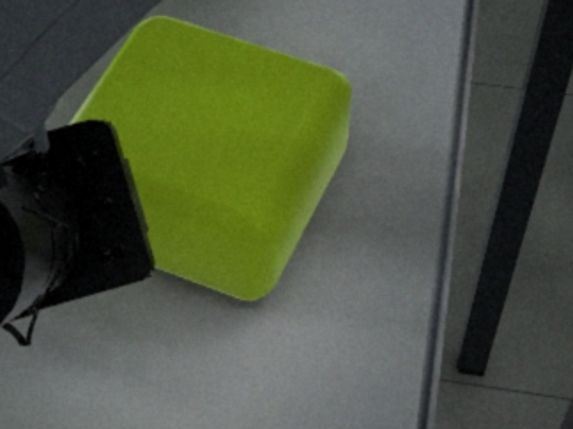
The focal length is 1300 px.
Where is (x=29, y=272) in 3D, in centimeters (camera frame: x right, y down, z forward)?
(-8.2, 1.9, 41.1)

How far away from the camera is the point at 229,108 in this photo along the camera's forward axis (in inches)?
25.98

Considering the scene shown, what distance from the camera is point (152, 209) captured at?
0.631 metres

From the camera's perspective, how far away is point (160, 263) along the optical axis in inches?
26.16

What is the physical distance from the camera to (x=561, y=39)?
1.367 meters

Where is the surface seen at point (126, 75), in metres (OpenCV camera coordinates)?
(-0.083, -0.072, 0.673)

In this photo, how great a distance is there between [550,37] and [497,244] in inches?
14.76

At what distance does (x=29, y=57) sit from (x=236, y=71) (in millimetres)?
345

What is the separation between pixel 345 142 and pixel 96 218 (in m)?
0.233

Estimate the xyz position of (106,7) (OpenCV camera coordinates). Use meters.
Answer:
(-0.046, -0.053, 0.336)

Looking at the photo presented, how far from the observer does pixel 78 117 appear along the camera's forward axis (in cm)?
66.3

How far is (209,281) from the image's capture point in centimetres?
65.8

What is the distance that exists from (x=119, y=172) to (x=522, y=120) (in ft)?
3.380

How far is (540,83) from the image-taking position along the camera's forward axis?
142.4 centimetres

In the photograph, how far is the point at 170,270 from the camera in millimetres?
666

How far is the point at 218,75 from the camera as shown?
2.210 ft
